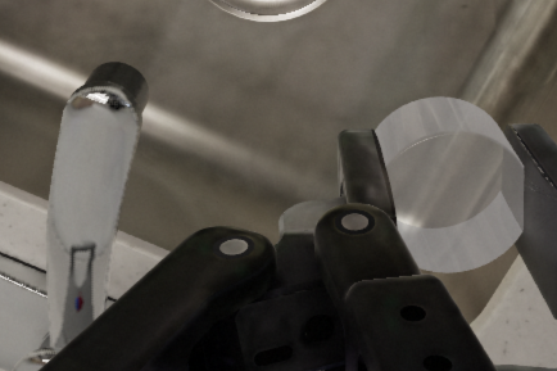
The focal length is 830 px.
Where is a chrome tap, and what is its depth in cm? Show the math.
Position in the image: (100, 163)
Opposite edges: (48, 198), (121, 213)
Apparent size = sqrt((121 - 48)^2 + (213 - 198)^2) = 75 px
Actual size ≈ 2.5 cm
Depth = focal length * actual size / apparent size = 830 * 2.5 / 75 = 27.7 cm
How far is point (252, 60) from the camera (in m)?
0.567
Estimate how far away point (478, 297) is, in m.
0.489
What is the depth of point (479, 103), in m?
0.565
